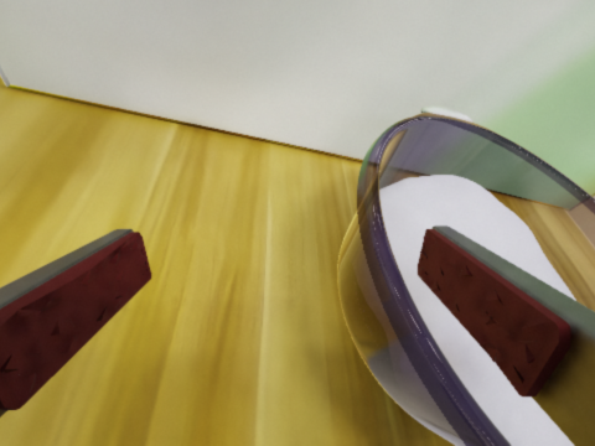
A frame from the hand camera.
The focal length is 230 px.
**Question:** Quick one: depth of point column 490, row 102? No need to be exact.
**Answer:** About 37 centimeters

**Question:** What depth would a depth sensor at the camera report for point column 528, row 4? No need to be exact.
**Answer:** About 28 centimeters

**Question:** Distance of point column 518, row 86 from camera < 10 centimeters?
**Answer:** No

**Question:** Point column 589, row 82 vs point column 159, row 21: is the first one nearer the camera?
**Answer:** No

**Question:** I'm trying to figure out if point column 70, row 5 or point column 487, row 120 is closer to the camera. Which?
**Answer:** Point column 70, row 5

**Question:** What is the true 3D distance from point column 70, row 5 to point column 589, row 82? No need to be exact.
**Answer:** About 72 centimeters

